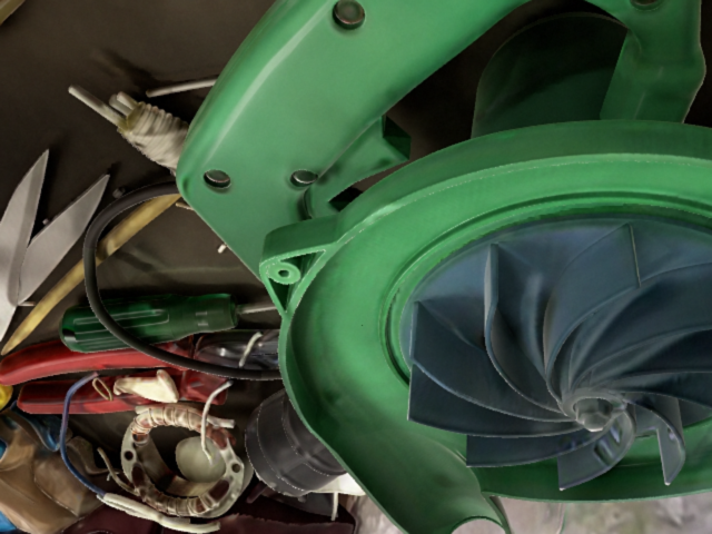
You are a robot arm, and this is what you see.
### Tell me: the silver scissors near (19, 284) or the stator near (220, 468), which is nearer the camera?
The silver scissors

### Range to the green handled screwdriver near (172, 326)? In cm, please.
Approx. 42.4 cm

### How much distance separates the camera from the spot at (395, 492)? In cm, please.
Approx. 32.5 cm

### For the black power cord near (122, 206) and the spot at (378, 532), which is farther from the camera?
The spot at (378, 532)

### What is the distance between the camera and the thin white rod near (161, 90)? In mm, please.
Approx. 331 mm

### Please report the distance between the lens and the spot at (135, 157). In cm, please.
Approx. 36.3 cm

